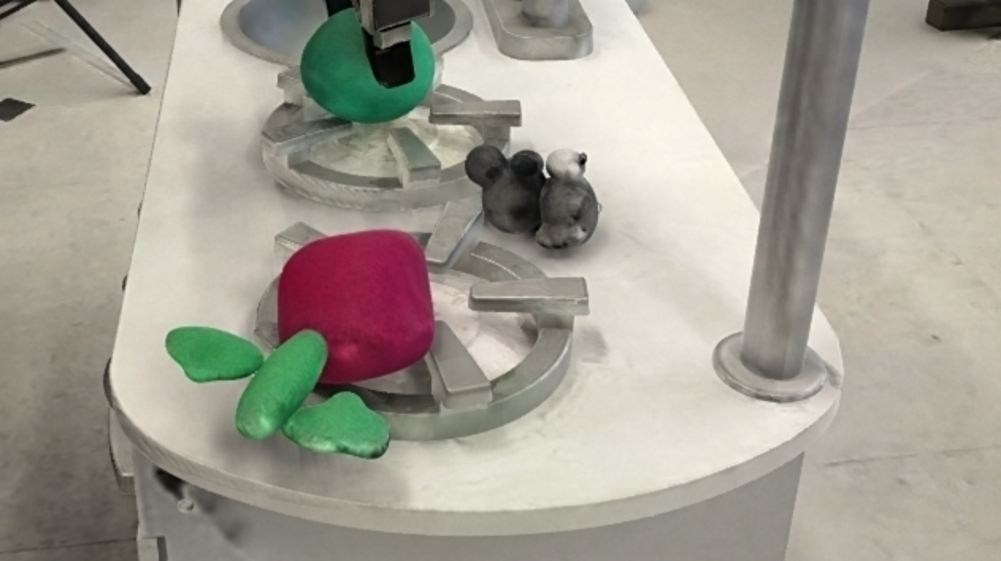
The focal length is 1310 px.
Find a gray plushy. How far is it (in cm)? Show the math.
Position in the image: (514, 179)
Endpoints: (482, 195), (597, 201)
Apparent span = √((597 - 482)² + (201 - 195)²) = 115 px
Real span ≈ 5.4 cm
Distance = focal length × real span / apparent span = 1310 × 5.4 / 115 = 61.5 cm
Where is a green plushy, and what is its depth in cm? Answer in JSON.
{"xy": [329, 84], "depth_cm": 64.4}
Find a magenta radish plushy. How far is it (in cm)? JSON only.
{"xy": [357, 317], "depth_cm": 47.3}
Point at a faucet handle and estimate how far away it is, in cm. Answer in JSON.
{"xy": [544, 10], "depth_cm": 80.3}
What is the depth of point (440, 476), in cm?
47.1
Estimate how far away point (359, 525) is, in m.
0.464
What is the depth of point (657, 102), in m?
0.750
